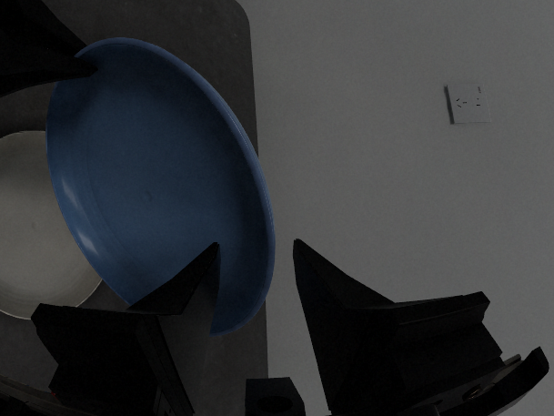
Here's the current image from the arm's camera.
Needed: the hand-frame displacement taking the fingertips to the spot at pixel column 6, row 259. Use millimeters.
left: 253 mm; down: 66 mm; forward: 64 mm
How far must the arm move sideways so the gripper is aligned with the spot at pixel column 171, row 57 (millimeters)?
left: 34 mm
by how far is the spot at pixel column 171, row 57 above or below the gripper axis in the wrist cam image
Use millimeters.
up: 85 mm
